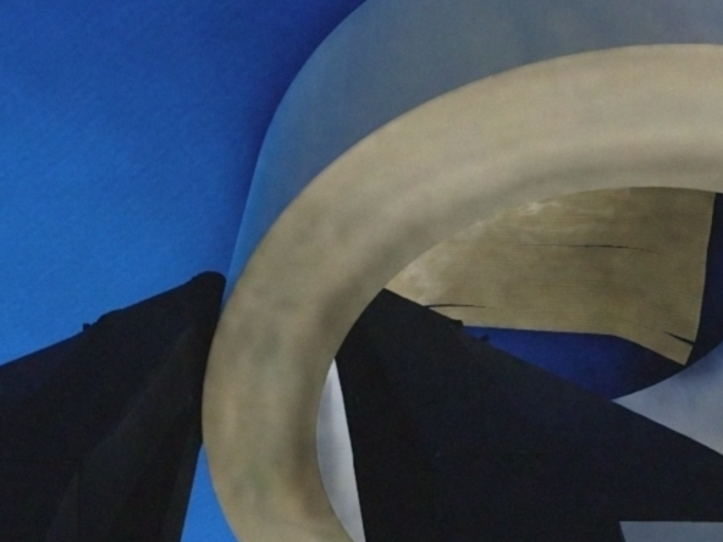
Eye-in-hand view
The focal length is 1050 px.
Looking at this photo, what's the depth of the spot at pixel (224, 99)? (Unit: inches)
7.4

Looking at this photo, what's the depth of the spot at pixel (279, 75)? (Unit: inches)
7.2

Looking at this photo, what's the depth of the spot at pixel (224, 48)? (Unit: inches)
7.2

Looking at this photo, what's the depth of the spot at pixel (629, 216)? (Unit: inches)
7.5

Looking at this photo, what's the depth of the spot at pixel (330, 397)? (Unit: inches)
6.3

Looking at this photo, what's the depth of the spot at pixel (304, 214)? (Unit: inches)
4.8

